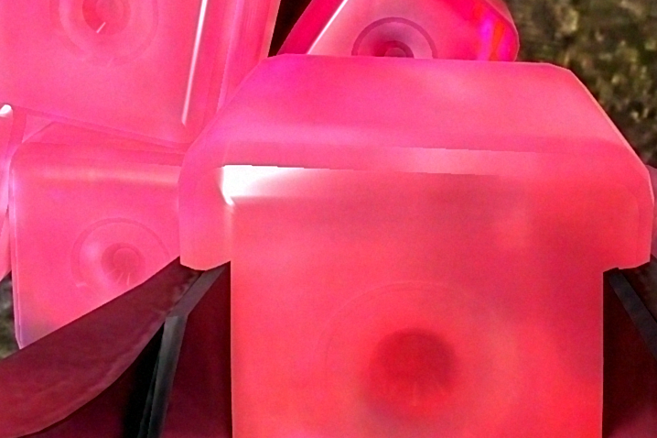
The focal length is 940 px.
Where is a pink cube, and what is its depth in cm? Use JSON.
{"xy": [411, 233], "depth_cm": 11.1}
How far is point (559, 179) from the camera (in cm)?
11.0
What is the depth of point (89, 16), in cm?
20.8
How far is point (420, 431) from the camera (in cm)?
11.9
